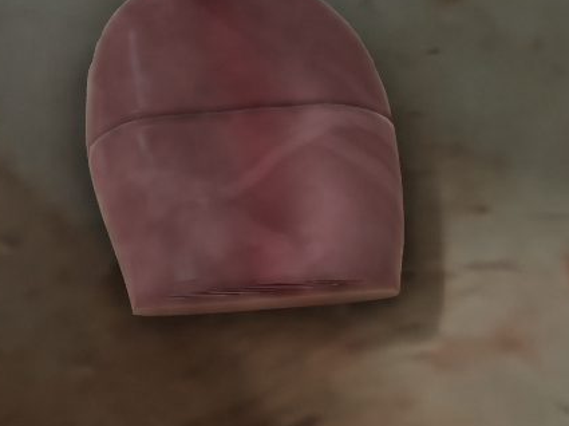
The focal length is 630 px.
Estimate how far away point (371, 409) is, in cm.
17.4
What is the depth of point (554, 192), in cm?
18.9
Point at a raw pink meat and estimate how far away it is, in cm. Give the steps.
Pixel: (317, 208)
Endpoints: (103, 220), (402, 197)
Span in the image = sqrt((402 - 103)^2 + (220 - 197)^2) = 300 px
Physical span: about 8.0 cm
Depth = focal length * physical span / span in the image = 630 * 8.0 / 300 = 16.8 cm
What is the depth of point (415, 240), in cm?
18.6
